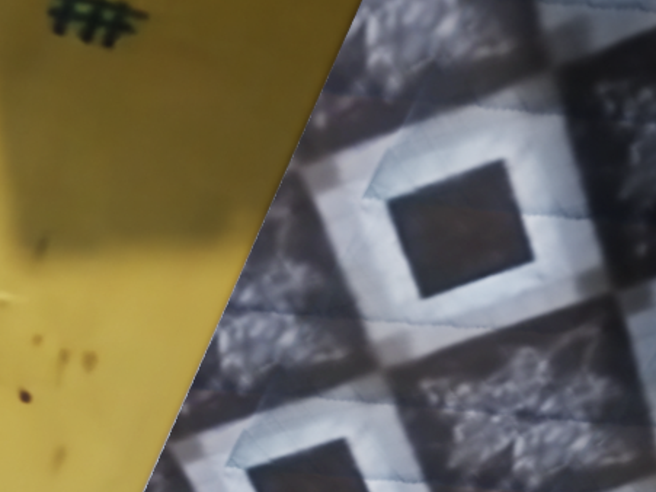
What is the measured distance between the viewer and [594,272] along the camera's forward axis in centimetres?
83.8

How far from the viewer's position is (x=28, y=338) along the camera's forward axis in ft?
0.842

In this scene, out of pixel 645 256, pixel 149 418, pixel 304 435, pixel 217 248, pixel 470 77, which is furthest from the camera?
pixel 304 435

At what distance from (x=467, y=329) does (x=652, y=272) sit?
0.495 feet

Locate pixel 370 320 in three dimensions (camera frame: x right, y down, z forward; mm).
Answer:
(34, 60, 853)

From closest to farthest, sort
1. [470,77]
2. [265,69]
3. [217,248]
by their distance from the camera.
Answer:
[265,69] < [217,248] < [470,77]

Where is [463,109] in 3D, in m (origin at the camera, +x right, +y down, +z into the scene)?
(0.098, -0.099, 0.770)

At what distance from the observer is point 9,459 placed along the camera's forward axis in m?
0.274

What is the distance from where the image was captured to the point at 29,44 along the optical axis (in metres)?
0.222

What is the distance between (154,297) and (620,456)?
0.753m

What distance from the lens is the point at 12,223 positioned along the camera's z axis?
24.2 centimetres

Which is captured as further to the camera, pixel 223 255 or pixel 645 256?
pixel 645 256

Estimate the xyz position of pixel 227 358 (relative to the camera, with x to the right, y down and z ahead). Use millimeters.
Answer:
(-82, 93, 867)

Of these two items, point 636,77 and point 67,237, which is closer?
point 67,237

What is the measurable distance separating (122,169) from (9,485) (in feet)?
0.323

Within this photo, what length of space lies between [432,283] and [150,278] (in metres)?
0.602

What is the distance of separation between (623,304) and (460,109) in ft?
0.715

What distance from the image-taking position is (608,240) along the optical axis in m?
0.824

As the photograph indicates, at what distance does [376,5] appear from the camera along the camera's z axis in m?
0.732

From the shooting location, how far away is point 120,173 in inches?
9.32

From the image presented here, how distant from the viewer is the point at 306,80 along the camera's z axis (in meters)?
0.228

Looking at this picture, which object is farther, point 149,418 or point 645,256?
point 645,256

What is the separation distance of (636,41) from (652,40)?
0.011 m
